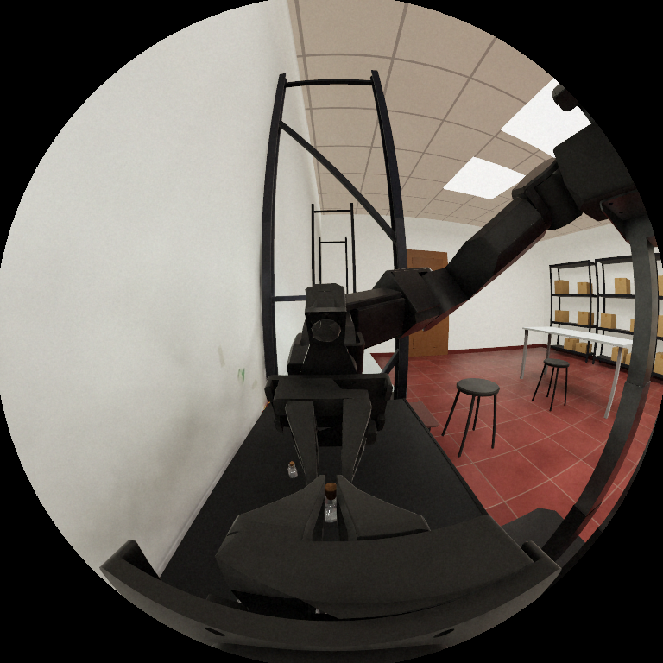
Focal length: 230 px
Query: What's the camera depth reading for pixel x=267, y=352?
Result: 64.0 centimetres
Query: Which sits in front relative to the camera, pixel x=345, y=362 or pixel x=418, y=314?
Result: Pixel x=345, y=362
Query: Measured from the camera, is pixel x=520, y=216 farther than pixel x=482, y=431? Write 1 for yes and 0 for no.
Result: 0
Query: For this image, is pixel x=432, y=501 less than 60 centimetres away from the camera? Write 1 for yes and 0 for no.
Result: 1
